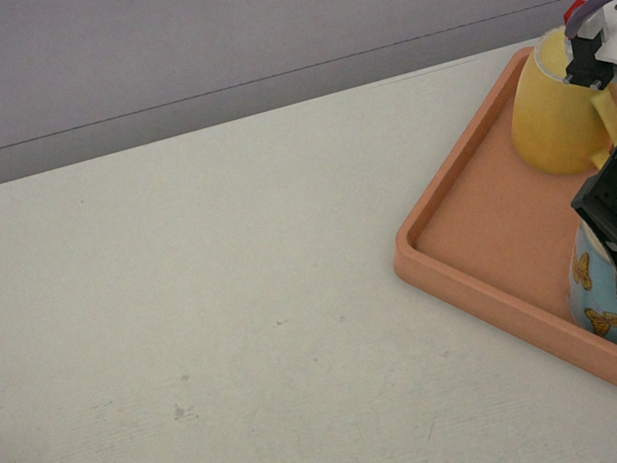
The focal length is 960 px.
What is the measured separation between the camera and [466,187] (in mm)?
780

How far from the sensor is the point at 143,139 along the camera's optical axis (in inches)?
36.85

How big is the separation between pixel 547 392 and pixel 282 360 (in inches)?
7.91

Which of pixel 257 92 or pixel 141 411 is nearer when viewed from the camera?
pixel 141 411

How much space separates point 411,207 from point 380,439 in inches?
7.88

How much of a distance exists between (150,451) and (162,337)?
9.3 cm

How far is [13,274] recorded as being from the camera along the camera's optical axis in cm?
82.2

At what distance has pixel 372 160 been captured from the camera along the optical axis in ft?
2.72

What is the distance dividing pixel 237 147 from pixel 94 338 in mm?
210

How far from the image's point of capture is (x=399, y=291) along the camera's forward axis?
762mm

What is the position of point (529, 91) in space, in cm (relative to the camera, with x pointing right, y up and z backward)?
(16.6, 10.5, -72.1)

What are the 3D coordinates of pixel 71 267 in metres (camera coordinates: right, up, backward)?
(-0.200, -0.030, -0.817)

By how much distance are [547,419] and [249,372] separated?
226 millimetres

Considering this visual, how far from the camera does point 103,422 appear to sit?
741 millimetres

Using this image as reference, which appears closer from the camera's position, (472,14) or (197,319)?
(197,319)

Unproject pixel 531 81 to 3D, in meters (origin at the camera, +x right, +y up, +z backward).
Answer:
(0.166, 0.112, -0.715)

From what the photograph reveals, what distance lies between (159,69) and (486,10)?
304mm

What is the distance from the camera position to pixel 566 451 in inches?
26.78

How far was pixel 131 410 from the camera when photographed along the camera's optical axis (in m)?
0.74

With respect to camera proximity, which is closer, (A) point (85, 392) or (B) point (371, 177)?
(A) point (85, 392)

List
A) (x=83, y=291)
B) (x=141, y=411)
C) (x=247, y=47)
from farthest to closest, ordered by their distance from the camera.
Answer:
1. (x=247, y=47)
2. (x=83, y=291)
3. (x=141, y=411)

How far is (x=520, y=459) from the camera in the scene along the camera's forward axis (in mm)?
682

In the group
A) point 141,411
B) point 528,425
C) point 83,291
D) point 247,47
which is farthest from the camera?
point 247,47
